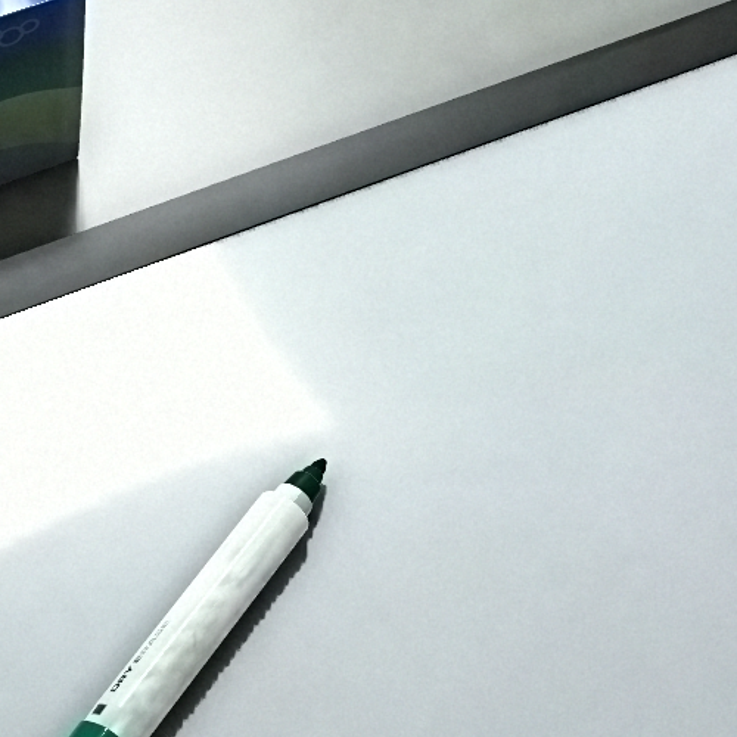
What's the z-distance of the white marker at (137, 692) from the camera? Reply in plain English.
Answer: Around 4.1 ft.
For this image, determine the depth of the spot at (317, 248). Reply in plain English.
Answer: It's about 4.5 ft away.
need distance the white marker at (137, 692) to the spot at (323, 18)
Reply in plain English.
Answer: I'd say 0.9 ft.
